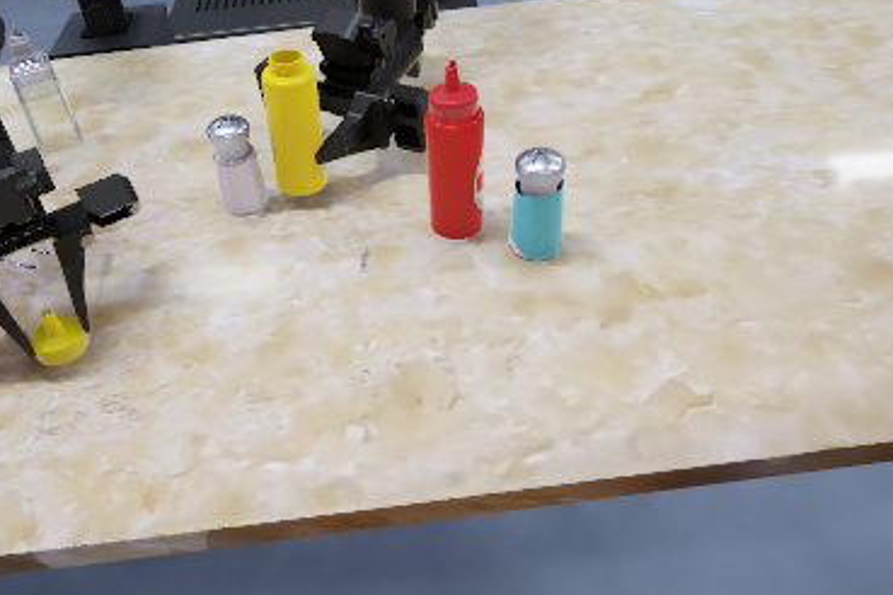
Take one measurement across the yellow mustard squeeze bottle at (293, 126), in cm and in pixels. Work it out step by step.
Physical size: about 13.1 cm
Edges: (285, 48), (301, 195)
Size in pixels = sqrt((301 - 285)^2 + (195 - 48)^2) = 148 px
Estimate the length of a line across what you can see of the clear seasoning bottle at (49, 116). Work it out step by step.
Physical size: about 10.9 cm
Edges: (23, 53), (64, 151)
Size in pixels = sqrt((64 - 23)^2 + (151 - 53)^2) = 106 px
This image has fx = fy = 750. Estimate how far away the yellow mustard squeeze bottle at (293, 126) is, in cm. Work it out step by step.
Depth = focal length * physical size / size in pixels = 750 * 13.1 / 148 = 66.4 cm
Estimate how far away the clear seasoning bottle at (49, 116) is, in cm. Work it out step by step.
Depth = focal length * physical size / size in pixels = 750 * 10.9 / 106 = 77.1 cm
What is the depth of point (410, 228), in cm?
66.5
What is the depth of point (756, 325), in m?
0.545
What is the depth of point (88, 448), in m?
0.518
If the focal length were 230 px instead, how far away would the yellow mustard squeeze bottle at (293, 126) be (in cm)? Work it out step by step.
Depth = focal length * physical size / size in pixels = 230 * 13.1 / 148 = 20.4 cm
